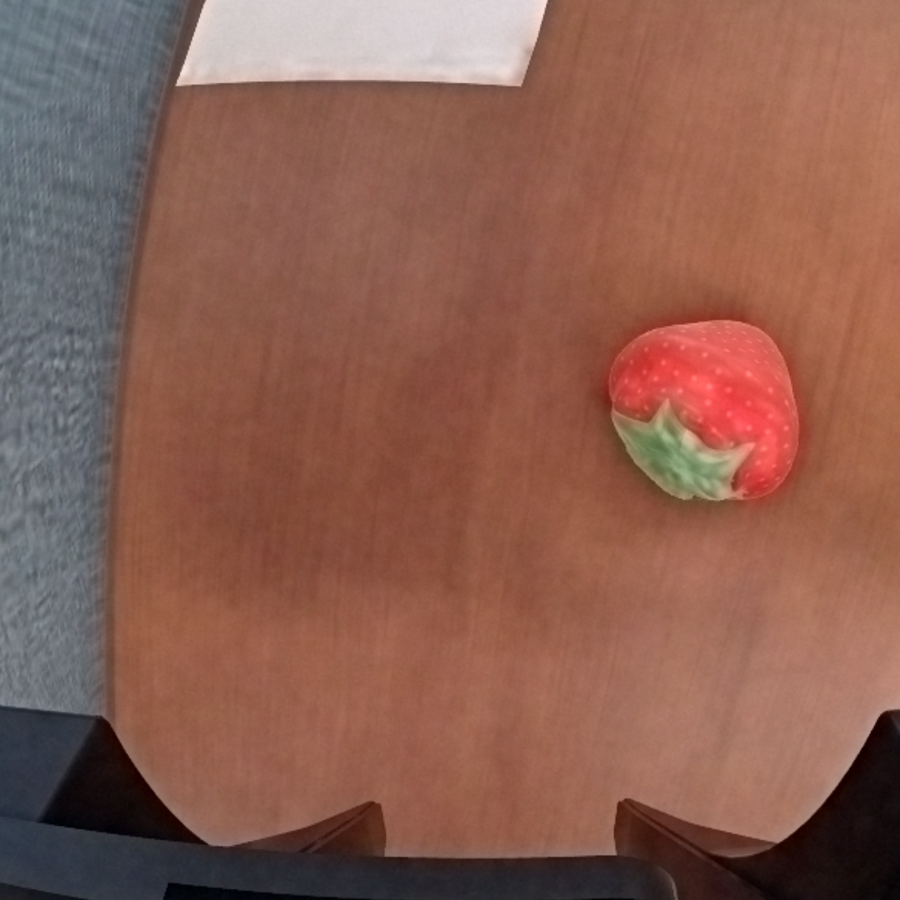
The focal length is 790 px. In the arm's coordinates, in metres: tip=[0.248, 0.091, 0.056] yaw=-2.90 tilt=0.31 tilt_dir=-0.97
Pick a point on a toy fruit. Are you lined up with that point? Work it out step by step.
Toy fruit: at (668, 411)
Going straight down, the gripper lands at: (519, 717)
Error right in the picture ≈ 0.031 m
Error up in the picture ≈ 0.083 m
Picture right, in the arm's axes = (cos(yaw), sin(yaw)) = (cos(-2.90), sin(-2.90)) = (-0.971, -0.239)
Picture up, in the arm's axes = (-sin(yaw), cos(yaw)) = (0.239, -0.971)
Move = error right * picture right + error up * picture up = 0.031 * (-0.971, -0.239) + 0.083 * (0.239, -0.971) = (-0.010, -0.088) m
Goal = tip + move = (0.248, 0.091) + (-0.010, -0.088) = (0.238, 0.003) m
Distance to move = sqrt((-0.010)^2 + (-0.088)^2) = 0.089 m
Lined up (within 0.02 m)? 0.089 >= 0.02, so no
